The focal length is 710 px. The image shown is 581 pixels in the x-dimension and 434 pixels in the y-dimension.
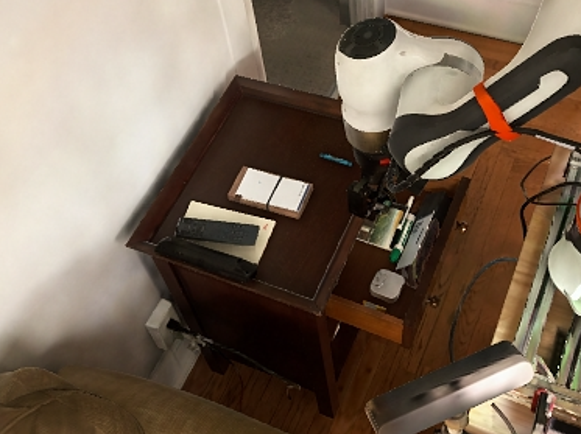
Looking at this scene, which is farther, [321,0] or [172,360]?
[321,0]

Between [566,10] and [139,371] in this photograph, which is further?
[139,371]

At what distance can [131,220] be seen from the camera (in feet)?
4.854

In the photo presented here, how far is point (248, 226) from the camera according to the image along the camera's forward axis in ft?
4.597

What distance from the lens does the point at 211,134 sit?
1572 mm

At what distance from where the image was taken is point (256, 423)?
3.925ft

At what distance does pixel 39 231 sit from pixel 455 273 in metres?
1.269

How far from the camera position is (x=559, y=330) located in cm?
118.3

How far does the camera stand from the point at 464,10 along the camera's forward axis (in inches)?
100.19

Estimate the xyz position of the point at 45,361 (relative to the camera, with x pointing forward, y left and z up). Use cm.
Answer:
(134.3, 46.8, -27.7)

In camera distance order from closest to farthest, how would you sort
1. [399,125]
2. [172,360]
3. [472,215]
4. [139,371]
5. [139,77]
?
[399,125] → [139,77] → [139,371] → [172,360] → [472,215]

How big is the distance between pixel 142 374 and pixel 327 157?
0.718 metres

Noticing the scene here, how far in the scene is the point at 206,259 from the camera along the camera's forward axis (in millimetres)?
1360

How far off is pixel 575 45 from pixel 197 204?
937 millimetres

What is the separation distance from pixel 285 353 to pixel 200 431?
1.641 ft

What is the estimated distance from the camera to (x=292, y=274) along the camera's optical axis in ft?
4.484

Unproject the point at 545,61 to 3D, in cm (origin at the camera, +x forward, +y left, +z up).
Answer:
(69.0, -24.7, 15.1)
